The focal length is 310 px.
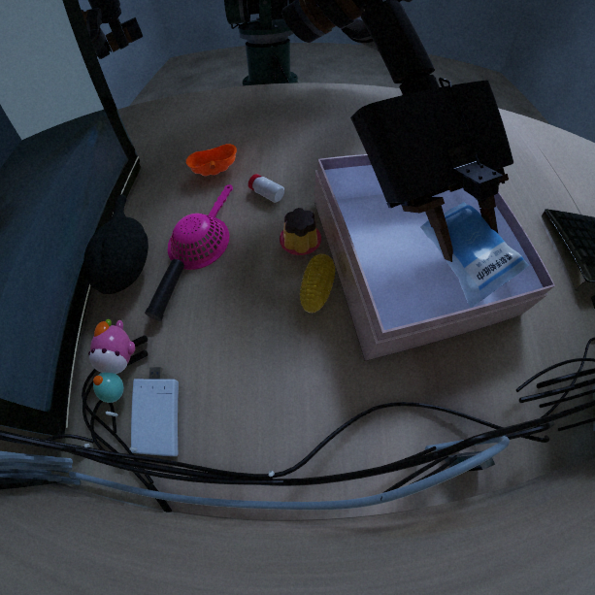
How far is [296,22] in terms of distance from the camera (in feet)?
0.734

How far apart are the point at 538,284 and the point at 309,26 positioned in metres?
0.350

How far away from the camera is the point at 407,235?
33.9 centimetres

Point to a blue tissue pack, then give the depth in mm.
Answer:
(482, 258), 257 mm

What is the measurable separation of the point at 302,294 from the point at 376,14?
0.905 ft

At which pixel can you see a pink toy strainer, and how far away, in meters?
(198,235), 0.315 meters

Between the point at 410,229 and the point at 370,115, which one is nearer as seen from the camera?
the point at 370,115

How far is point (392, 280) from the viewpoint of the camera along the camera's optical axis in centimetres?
31.3

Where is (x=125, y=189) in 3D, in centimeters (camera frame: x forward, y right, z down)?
(38.1, -24.6, -15.3)

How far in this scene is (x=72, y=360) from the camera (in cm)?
27.7

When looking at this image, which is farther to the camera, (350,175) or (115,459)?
(350,175)

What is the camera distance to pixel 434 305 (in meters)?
0.298

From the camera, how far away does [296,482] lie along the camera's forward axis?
0.194 meters

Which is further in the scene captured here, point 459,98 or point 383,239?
point 383,239

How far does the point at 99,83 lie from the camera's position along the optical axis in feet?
0.870

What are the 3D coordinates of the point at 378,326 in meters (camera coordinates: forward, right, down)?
(0.226, 0.060, 0.022)

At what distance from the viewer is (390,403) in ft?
0.840

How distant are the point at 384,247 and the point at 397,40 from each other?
21.7 centimetres

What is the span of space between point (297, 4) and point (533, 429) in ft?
1.444

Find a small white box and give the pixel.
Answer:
(149, 432)
